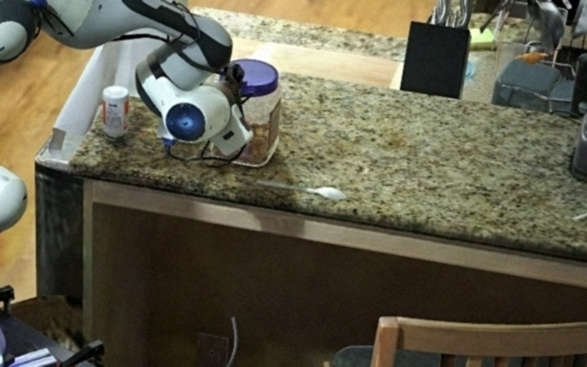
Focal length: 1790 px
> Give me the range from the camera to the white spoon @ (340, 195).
3.37 metres
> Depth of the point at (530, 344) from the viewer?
2.94 metres
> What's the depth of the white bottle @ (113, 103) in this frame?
3.44 metres
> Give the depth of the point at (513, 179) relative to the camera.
3.47 metres
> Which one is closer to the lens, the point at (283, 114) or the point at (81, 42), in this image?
the point at (81, 42)
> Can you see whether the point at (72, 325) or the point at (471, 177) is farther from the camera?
the point at (72, 325)
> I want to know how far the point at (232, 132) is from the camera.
3.17 metres
